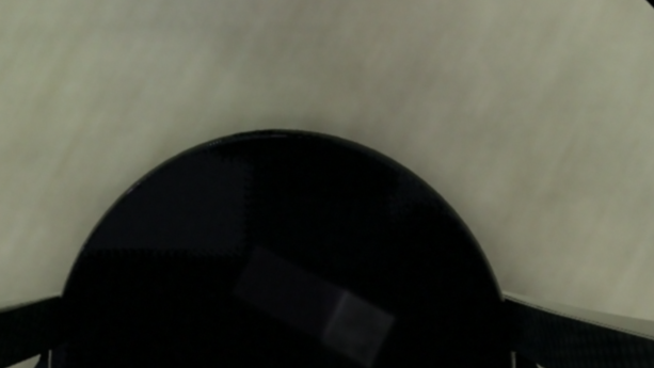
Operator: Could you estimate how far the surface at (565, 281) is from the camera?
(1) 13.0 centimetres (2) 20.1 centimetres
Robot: 1
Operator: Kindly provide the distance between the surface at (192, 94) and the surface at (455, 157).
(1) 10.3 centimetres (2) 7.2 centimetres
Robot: 2
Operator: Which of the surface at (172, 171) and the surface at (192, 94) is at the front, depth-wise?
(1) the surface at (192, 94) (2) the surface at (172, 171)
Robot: 2
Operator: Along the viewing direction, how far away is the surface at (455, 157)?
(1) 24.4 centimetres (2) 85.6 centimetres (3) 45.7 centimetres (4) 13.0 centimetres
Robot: 4
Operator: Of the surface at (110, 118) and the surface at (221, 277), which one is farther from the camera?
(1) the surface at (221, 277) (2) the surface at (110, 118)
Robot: 2
